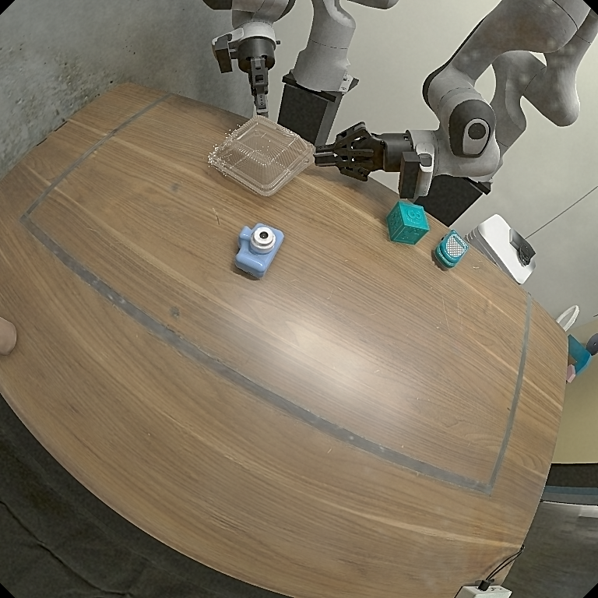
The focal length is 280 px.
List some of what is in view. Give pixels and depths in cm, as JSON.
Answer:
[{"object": "teal block", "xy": [414, 224], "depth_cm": 45.0}, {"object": "clear plastic container", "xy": [265, 158], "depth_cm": 40.4}, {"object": "teal toy phone", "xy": [448, 249], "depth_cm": 47.8}]

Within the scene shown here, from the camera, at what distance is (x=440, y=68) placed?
352 mm

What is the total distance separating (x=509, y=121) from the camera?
1.468 feet

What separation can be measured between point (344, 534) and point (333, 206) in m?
0.535

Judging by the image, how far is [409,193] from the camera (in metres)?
0.448

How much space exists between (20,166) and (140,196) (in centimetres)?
42.8

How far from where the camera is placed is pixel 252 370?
1.200 ft

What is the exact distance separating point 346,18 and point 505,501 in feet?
3.667

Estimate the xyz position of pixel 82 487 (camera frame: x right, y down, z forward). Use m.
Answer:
(-0.387, 0.337, 0.322)

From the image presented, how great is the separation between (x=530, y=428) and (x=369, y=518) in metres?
0.399

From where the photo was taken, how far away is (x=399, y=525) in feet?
1.029

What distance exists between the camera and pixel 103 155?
44.8 centimetres

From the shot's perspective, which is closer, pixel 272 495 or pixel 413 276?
pixel 272 495

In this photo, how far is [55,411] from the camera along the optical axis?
0.279m

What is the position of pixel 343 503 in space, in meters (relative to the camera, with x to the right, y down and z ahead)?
(0.062, 0.282, 0.318)

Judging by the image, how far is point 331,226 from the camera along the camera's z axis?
0.477m

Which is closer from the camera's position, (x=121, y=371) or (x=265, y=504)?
(x=265, y=504)

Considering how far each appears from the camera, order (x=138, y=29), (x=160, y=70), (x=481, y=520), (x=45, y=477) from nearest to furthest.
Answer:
(x=45, y=477), (x=481, y=520), (x=138, y=29), (x=160, y=70)
